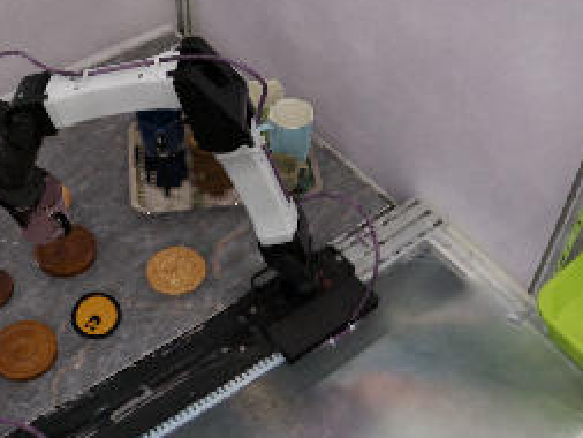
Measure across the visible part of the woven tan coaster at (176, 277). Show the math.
Real size: about 10.0 cm
Edge pixels: (149, 284), (202, 257)
Size in the image = sqrt((202 - 149)^2 + (284 - 257)^2) = 59 px
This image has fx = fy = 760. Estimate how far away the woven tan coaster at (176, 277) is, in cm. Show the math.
Depth = focal length * real size / size in the image = 760 * 10.0 / 59 = 128.8 cm
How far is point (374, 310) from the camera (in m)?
1.188
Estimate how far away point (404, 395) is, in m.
1.076
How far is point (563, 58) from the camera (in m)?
0.932
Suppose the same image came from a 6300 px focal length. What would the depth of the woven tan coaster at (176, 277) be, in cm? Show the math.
Depth = focal length * real size / size in the image = 6300 * 10.0 / 59 = 1067.8 cm
